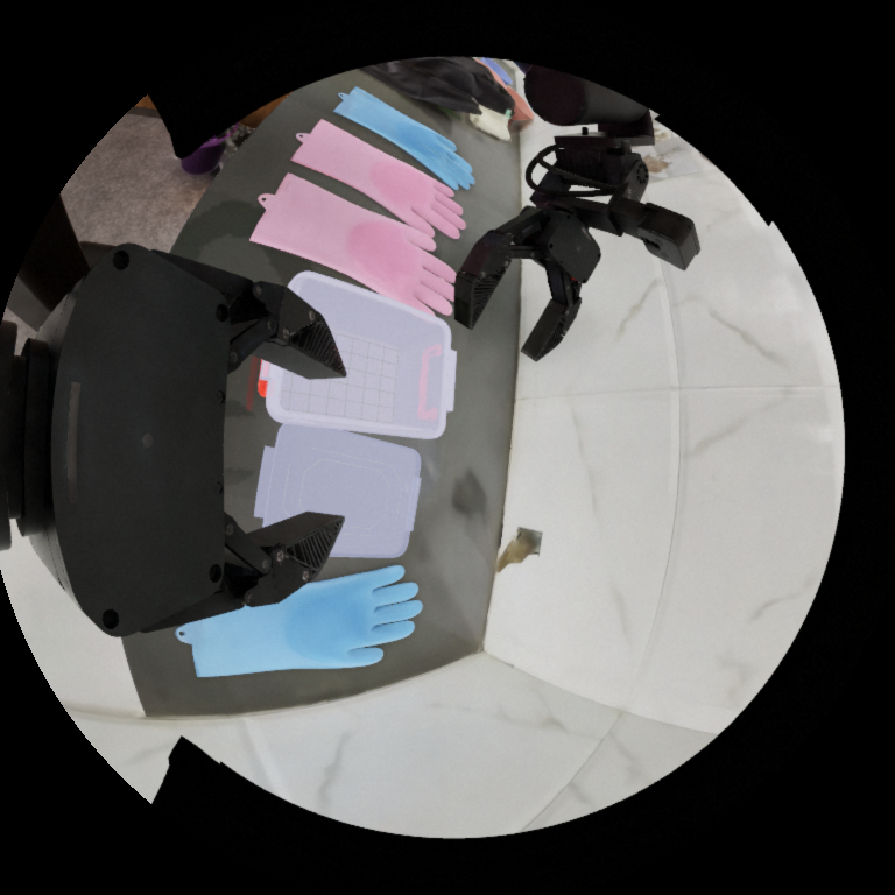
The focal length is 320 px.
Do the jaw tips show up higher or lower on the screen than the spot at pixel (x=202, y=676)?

higher

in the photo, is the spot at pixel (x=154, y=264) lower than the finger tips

no

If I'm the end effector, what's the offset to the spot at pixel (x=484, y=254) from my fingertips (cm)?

right by 10 centimeters / up by 16 centimeters / forward by 4 centimeters

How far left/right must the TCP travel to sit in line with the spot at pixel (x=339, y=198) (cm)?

left by 9 centimeters

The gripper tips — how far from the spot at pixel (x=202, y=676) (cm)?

about 33 centimeters

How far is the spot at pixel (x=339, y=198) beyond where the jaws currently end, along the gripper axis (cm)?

about 12 centimeters

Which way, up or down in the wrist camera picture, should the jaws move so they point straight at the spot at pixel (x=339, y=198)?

up

